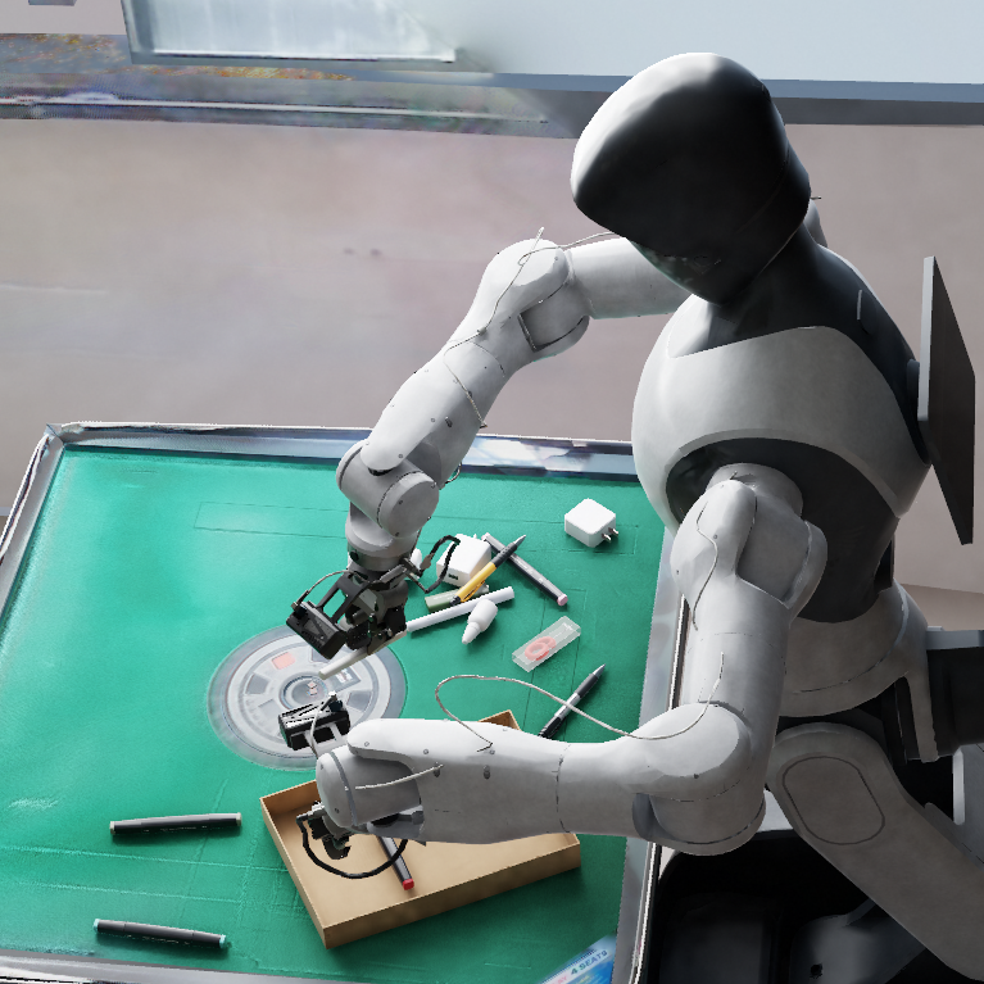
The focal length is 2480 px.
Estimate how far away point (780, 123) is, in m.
2.358
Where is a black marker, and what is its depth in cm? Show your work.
Location: (154, 828)
Endpoints: (110, 828), (242, 819)
Size in pixels = sqrt((242 - 110)^2 + (828 - 819)^2) = 132 px
Physical size: about 15.4 cm
Depth = focal length * physical size / size in pixels = 2480 * 15.4 / 132 = 289.3 cm
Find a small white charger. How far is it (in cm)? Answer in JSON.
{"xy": [580, 524], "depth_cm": 314.7}
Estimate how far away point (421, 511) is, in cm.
272.4
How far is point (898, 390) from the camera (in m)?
2.492
